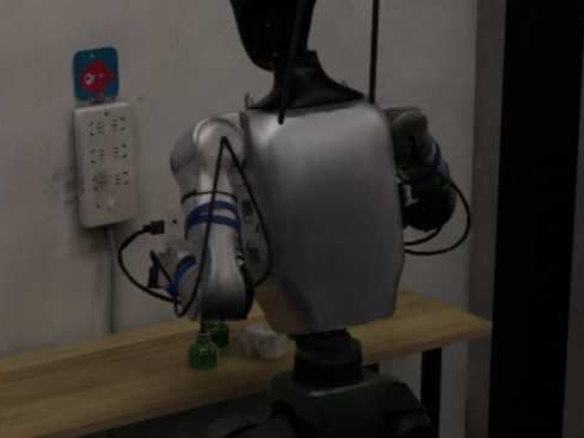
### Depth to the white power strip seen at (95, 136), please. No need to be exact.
Roughly 2.5 meters from the viewpoint.

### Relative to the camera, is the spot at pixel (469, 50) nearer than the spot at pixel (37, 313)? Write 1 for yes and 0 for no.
0

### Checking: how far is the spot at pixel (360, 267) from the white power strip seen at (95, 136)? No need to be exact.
0.5 meters

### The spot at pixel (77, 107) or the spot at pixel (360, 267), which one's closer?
The spot at pixel (360, 267), I think.

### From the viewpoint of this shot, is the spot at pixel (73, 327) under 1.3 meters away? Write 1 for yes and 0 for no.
0

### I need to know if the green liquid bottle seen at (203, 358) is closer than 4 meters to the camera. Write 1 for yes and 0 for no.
1

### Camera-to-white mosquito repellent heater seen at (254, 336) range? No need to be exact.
About 2.5 meters.

